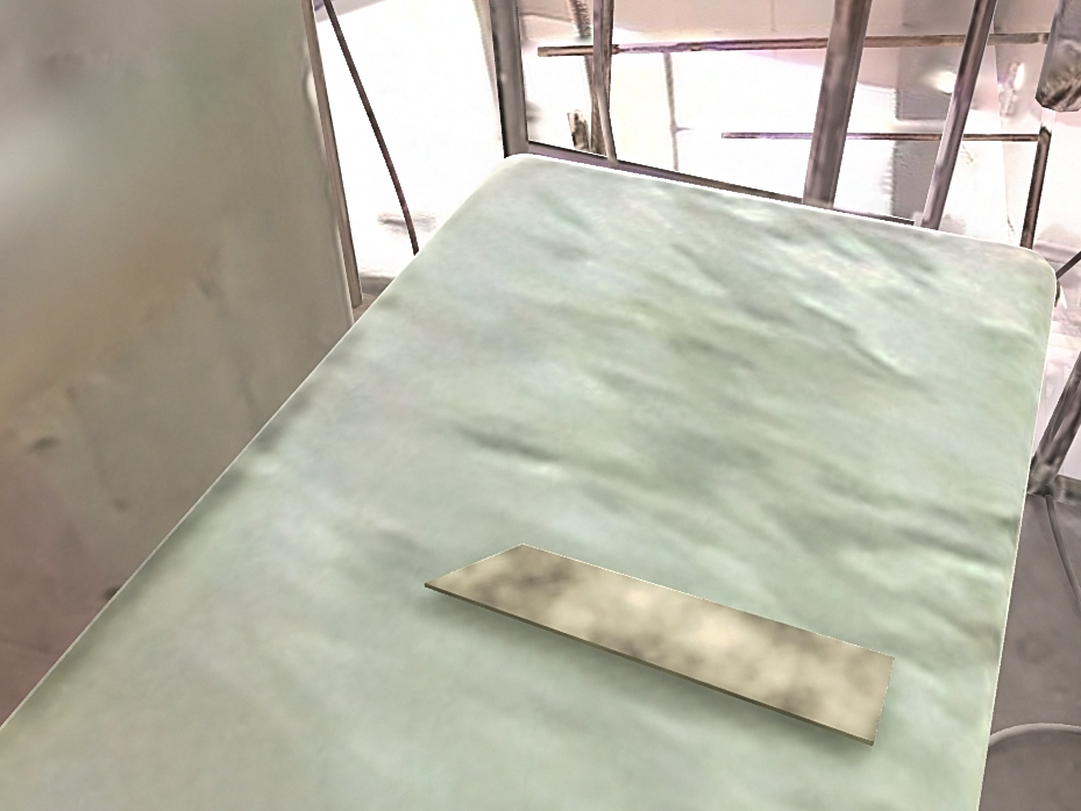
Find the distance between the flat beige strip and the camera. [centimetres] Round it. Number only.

14

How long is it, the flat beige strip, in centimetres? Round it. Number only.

6

